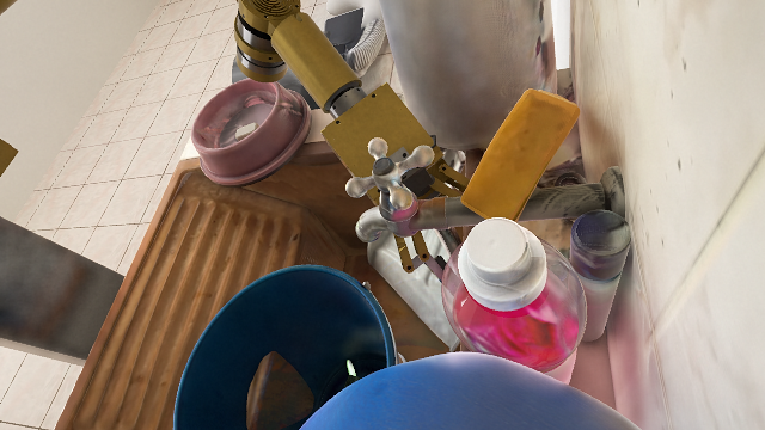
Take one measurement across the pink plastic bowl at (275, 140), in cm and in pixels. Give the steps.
Physical span: about 20.6 cm
Opposite edges: (199, 164), (302, 95)
Apparent span = sqrt((302 - 199)^2 + (164 - 95)^2) = 124 px
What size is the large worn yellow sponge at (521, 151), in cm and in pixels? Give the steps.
Physical span: about 8.4 cm
Opposite edges: (483, 217), (555, 94)
Apparent span = sqrt((555 - 483)^2 + (217 - 94)^2) = 143 px
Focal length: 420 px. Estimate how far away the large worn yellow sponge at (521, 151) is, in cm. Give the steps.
Distance from the camera = focal length * physical span / apparent span = 420 * 8.4 / 143 = 24.7 cm
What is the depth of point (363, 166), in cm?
40.4
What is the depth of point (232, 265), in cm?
68.3
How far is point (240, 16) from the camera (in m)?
0.445
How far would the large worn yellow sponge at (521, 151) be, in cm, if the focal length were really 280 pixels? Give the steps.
Distance from the camera = focal length * physical span / apparent span = 280 * 8.4 / 143 = 16.4 cm
